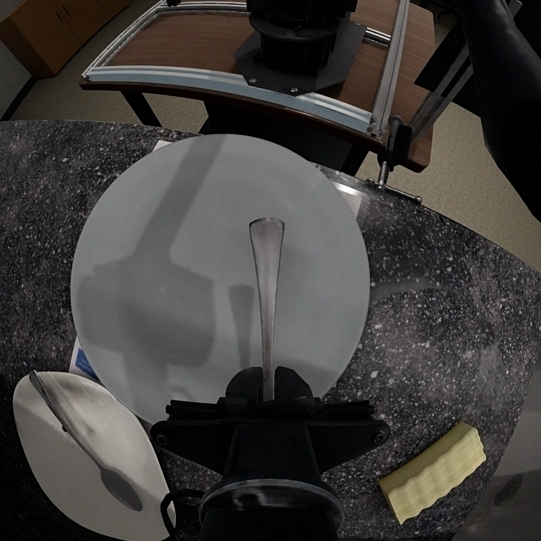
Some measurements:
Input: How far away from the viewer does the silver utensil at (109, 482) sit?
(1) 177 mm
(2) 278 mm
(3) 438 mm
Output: 1
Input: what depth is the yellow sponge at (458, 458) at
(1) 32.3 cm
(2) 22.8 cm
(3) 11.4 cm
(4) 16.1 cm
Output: 4
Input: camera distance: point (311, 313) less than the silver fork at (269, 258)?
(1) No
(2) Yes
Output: 1
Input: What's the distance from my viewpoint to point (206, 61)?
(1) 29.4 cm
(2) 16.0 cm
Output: 1
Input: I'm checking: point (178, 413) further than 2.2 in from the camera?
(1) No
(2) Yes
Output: 2
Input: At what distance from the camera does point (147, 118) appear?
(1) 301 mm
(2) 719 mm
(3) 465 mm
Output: 3
